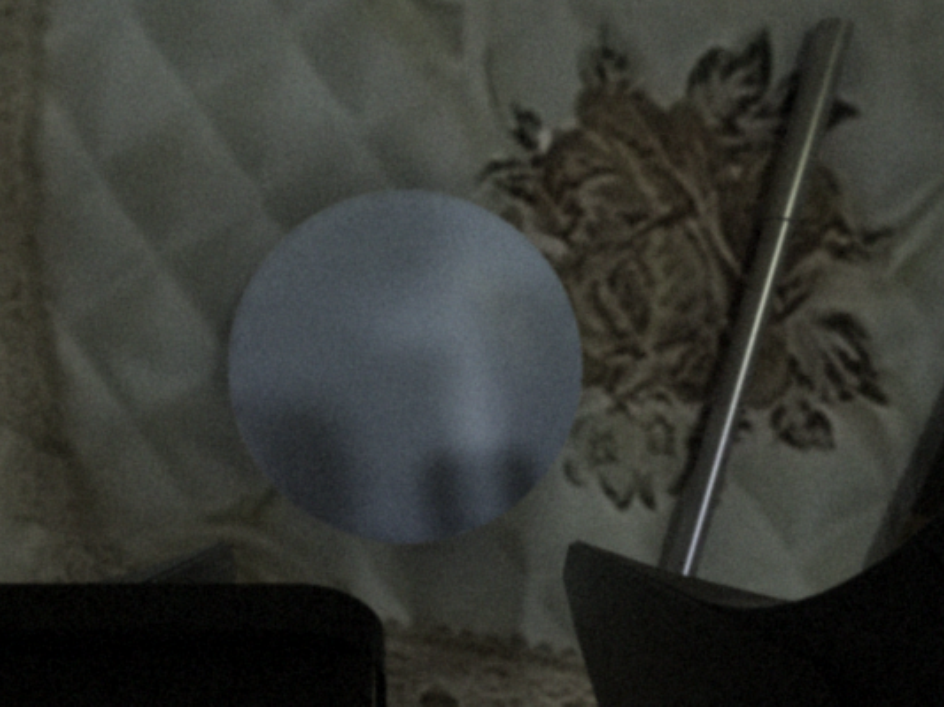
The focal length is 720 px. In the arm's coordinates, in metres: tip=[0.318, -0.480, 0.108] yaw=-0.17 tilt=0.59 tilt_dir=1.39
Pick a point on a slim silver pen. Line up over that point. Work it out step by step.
Slim silver pen: at (716, 436)
Spot straight below the gripper: (398, 527)
Offset right in the image ≈ 0.078 m
Offset up in the image ≈ 0.025 m
Image right, in the arm's axes = (cos(yaw), sin(yaw)) = (cos(-0.17), sin(-0.17)) = (0.986, -0.169)
Image up, in the arm's axes = (-sin(yaw), cos(yaw)) = (0.169, 0.986)
Move = offset right × image right + offset up × image up = 0.078 × (0.986, -0.169) + 0.025 × (0.169, 0.986) = (0.081, 0.011) m
Target = tip + move = (0.318, -0.480) + (0.081, 0.011) = (0.399, -0.469) m
Distance to move = √(0.081² + 0.011²) = 0.082 m
Lined up to begin with (within 0.02 m)? 0.082 ≥ 0.02, so no
